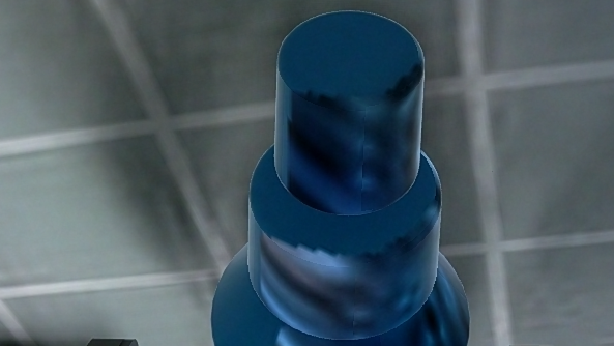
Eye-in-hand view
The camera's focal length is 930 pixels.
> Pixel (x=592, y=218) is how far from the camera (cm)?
15.7 centimeters
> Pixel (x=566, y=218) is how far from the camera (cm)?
15.8 centimeters
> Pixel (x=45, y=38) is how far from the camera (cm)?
13.3 centimeters
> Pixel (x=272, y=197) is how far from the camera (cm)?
12.4 centimeters
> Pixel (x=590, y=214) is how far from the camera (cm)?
15.7 centimeters
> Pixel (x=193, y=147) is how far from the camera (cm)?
14.8 centimeters
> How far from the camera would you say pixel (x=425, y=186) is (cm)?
12.5 centimeters
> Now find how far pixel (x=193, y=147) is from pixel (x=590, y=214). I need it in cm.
6.8 centimeters
